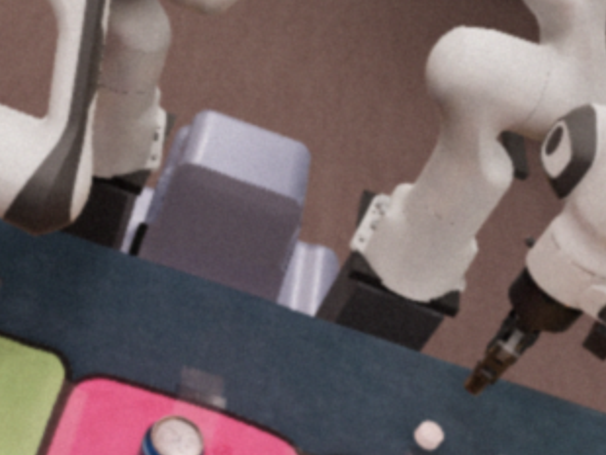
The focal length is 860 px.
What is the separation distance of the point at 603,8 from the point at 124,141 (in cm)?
63.7

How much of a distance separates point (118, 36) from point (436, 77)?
40.5cm

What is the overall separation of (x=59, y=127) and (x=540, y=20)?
0.673 meters

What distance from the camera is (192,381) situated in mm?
1037

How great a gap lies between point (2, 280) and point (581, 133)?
26.80 inches

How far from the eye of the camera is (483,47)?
3.515ft

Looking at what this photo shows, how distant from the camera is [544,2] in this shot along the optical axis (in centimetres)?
108.7

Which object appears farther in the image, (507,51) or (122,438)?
(507,51)

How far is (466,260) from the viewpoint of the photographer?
1288 millimetres

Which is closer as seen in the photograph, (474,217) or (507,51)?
(507,51)

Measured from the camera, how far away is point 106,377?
3.246 feet

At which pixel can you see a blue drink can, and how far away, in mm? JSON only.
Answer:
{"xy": [169, 440], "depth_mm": 832}

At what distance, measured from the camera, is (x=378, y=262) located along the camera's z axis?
128.9 cm

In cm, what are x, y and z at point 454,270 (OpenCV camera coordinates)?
(21.9, 6.4, 128.6)

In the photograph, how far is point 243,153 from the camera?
4.476 ft

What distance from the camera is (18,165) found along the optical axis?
716mm

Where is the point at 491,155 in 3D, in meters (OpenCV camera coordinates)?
(0.242, -0.093, 1.154)
